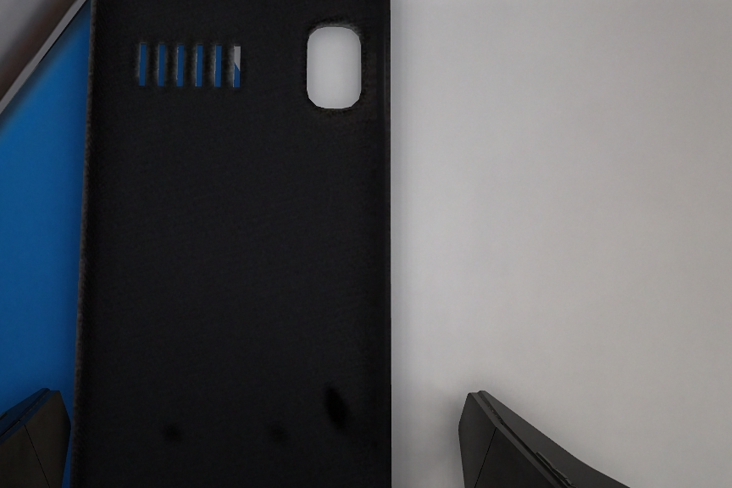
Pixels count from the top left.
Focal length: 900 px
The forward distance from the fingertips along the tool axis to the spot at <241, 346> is 1 cm.
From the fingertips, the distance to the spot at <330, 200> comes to 4 cm.
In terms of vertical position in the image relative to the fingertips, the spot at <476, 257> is further up.
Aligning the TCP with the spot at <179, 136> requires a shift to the left.
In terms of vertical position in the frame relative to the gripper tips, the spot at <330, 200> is further up.
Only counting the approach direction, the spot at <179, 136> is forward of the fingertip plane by 4 cm.
